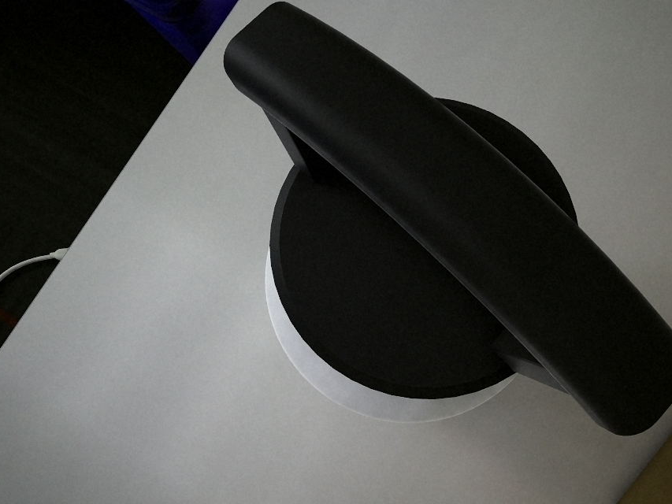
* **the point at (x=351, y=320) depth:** 11.2 centimeters
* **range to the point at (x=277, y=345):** 35.2 centimeters
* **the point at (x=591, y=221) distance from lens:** 35.7 centimeters
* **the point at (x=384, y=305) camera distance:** 11.3 centimeters
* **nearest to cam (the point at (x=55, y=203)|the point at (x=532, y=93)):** the point at (x=532, y=93)
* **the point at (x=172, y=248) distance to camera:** 37.0 centimeters
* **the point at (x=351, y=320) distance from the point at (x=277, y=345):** 24.8 centimeters
